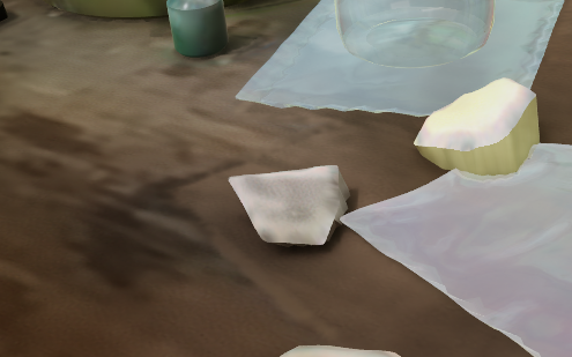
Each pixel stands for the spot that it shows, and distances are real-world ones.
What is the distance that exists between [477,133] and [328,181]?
0.05m

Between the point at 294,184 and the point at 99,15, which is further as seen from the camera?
the point at 99,15

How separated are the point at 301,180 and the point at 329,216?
0.02 metres

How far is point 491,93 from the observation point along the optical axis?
13.34 inches

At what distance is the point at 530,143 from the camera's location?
33.0 cm

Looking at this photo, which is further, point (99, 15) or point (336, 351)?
point (99, 15)

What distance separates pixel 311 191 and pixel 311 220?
1.2 cm

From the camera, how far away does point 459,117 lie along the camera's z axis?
1.091ft

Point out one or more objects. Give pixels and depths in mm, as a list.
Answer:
- small green dropper bottle (201, 22): 416 mm

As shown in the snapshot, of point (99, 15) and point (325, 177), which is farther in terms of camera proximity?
point (99, 15)

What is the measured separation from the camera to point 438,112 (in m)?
0.34

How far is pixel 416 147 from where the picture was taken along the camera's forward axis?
337mm

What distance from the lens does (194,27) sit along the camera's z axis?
1.366 feet

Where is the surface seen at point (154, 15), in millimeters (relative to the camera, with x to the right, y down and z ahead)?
(-62, -77, 466)

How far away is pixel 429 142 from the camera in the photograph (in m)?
0.33

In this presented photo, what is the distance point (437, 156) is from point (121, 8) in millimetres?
201

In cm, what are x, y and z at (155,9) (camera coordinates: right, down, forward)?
(-6.1, -7.9, 46.4)

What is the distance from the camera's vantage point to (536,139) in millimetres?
331
